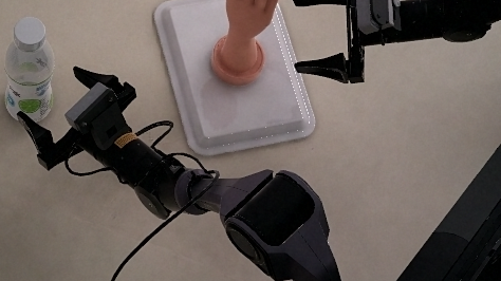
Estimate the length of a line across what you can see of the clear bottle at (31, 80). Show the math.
Physical size: about 5.8 cm
Edge pixels: (7, 80), (50, 80)
Size in the image = 50 - 7 = 43 px
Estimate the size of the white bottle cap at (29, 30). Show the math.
Physical size: about 4.4 cm
Edge pixels: (29, 17), (29, 50)
Size in the image = 50 - 17 = 33 px
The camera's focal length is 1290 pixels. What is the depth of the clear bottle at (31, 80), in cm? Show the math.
Depth = focal length * physical size / size in the image = 1290 * 5.8 / 43 = 174.0 cm
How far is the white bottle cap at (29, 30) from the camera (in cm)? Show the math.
Depth = focal length * physical size / size in the image = 1290 * 4.4 / 33 = 172.0 cm
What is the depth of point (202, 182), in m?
1.555
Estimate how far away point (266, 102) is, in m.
1.873
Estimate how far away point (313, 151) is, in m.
1.869
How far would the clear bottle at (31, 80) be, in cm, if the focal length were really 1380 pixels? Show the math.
Depth = focal length * physical size / size in the image = 1380 * 5.8 / 43 = 186.1 cm
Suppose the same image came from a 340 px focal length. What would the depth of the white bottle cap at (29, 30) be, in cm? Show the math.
Depth = focal length * physical size / size in the image = 340 * 4.4 / 33 = 45.3 cm
